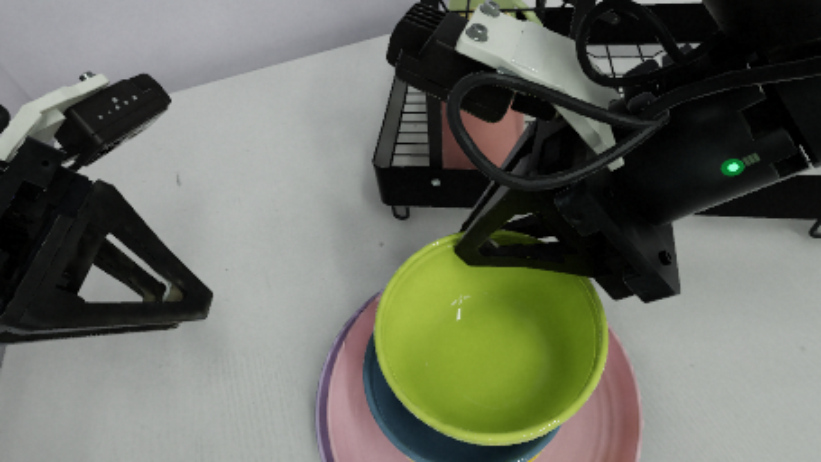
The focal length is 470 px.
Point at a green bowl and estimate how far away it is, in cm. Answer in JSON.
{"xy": [444, 322], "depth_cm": 28.2}
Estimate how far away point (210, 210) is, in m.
0.495
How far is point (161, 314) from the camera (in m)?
0.223
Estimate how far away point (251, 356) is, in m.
0.383
